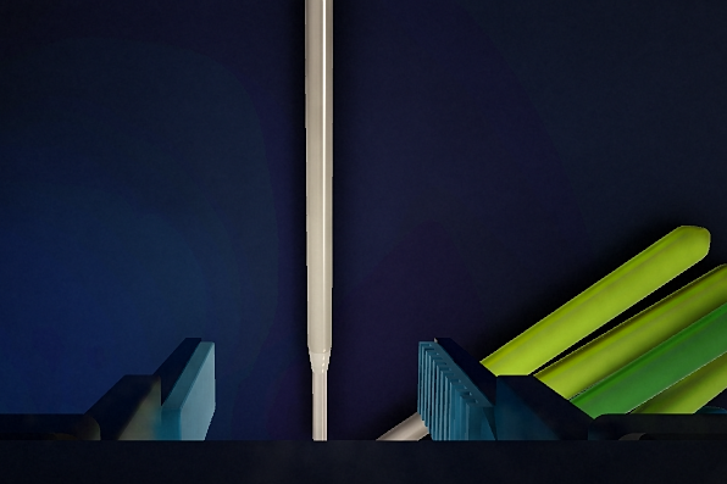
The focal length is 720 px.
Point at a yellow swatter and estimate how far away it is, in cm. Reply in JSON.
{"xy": [555, 324], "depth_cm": 22.9}
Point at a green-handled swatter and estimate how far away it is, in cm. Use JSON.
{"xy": [645, 367], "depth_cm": 22.1}
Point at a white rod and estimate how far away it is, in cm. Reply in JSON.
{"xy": [316, 133], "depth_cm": 21.3}
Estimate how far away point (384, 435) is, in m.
0.247
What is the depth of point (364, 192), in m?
0.226
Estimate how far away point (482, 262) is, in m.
0.234
